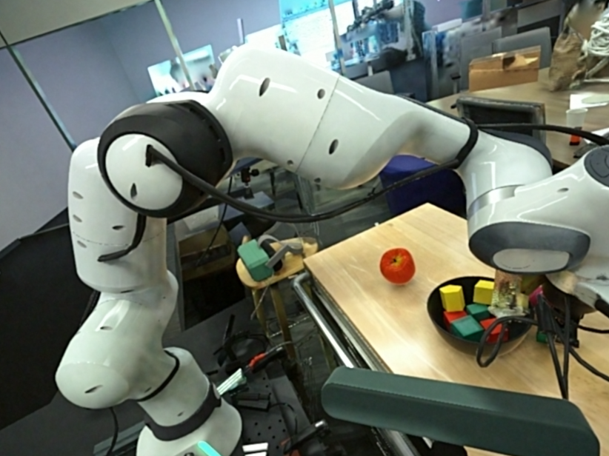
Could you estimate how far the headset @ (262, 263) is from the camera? about 1053 millimeters
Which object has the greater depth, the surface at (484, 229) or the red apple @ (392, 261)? the red apple @ (392, 261)
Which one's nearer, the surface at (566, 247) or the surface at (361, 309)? the surface at (566, 247)
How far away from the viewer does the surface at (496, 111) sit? about 1523 millimeters
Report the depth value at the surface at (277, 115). about 310 millimeters
